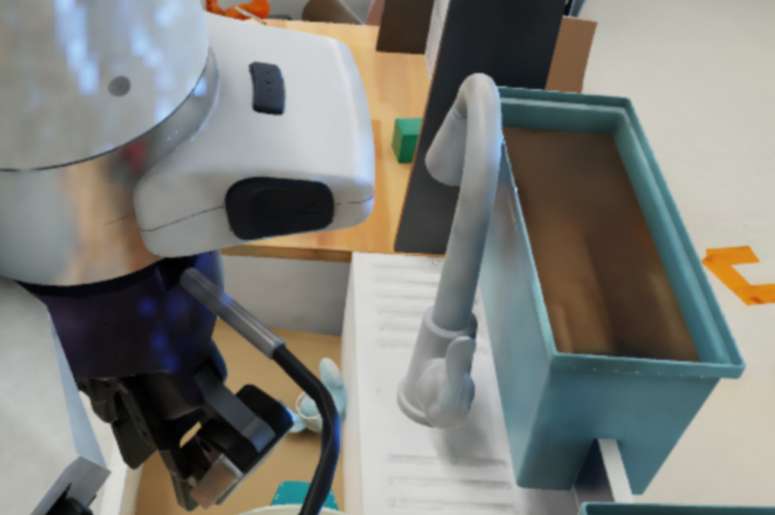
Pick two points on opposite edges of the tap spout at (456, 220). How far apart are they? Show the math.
Physical span ~ 15.5 cm
Endpoints: (445, 330), (471, 74)
Span in the image = sqrt((471 - 445)**2 + (330 - 74)**2) = 257 px
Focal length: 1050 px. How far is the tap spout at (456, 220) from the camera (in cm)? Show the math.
Depth = focal length * physical span / span in the image = 1050 * 15.5 / 257 = 63.3 cm
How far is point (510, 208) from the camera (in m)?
0.63
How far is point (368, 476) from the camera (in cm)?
66.2
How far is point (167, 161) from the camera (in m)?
0.27
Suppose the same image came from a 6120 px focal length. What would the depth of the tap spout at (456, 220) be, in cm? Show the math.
Depth = focal length * physical span / span in the image = 6120 * 15.5 / 257 = 369.1 cm
